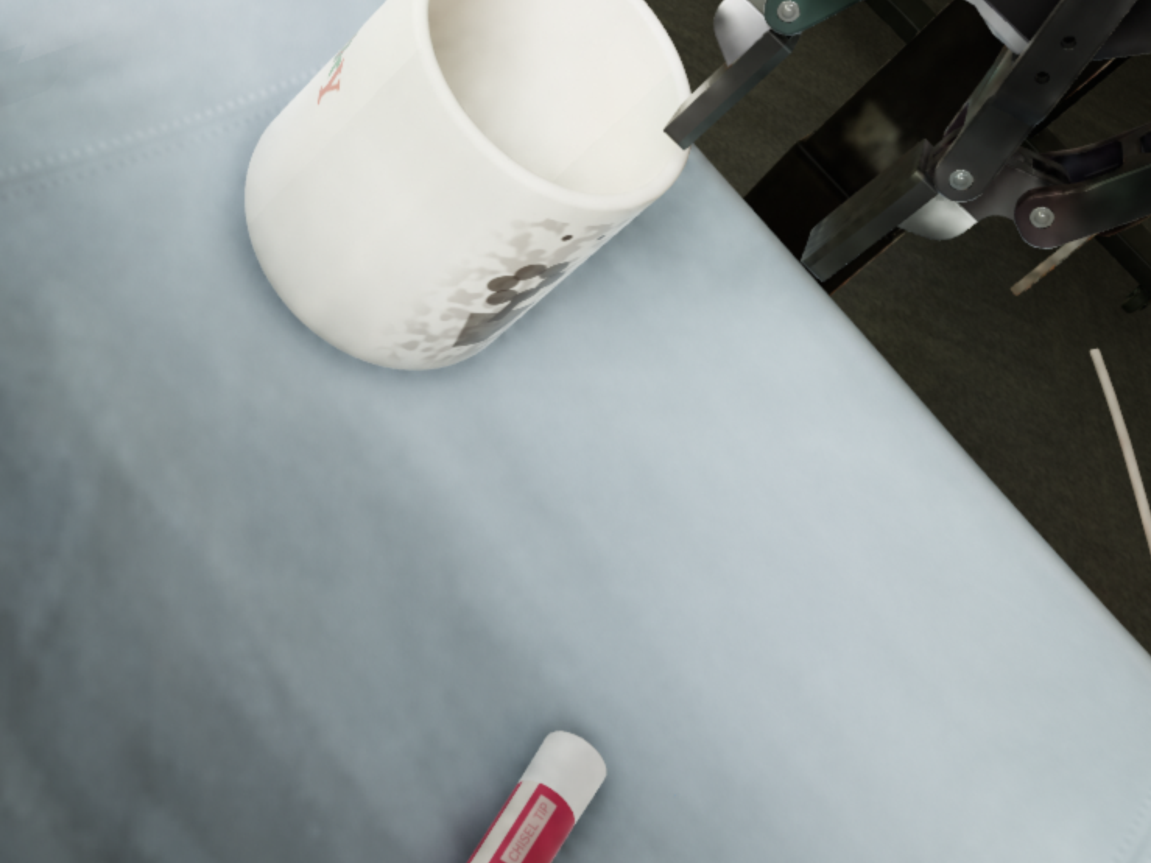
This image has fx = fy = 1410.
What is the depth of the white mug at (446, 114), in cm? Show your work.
Actual size ≈ 8.6 cm
Endpoints: (366, 22), (577, 266)
Size in pixels = √((577 − 366)² + (266 − 22)²) = 323 px
Distance from the camera = focal length × actual size / size in pixels = 1410 × 8.6 / 323 = 37.5 cm
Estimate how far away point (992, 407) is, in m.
1.546
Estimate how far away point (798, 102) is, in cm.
171.1
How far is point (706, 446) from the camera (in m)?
0.467
